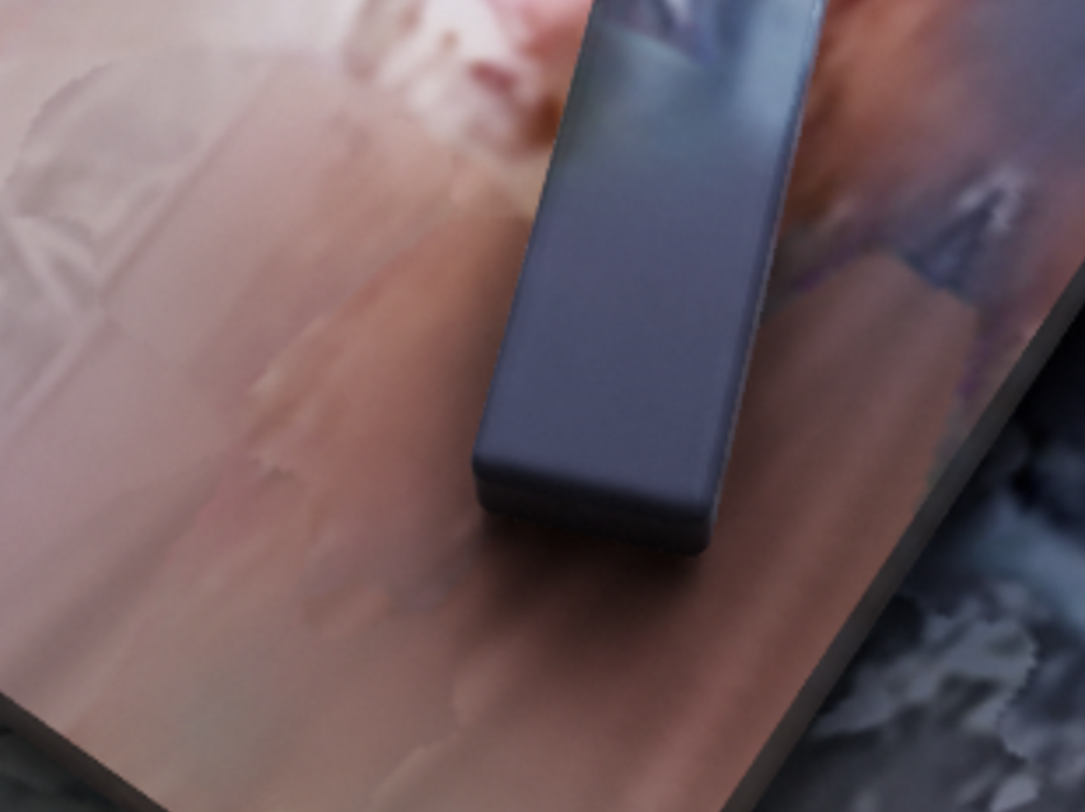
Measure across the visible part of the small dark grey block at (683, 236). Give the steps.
Physical size: about 3.0 cm
Endpoints: (539, 205), (772, 256)
Size in the image = sqrt((772 - 539)^2 + (256 - 205)^2) = 239 px
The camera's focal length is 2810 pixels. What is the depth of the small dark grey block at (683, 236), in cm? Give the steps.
Depth = focal length * physical size / size in the image = 2810 * 3.0 / 239 = 35.3 cm
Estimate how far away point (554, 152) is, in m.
0.363
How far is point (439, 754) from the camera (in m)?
0.339
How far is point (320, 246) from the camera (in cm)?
37.6
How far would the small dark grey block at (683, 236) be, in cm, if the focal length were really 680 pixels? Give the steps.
Depth = focal length * physical size / size in the image = 680 * 3.0 / 239 = 8.5 cm
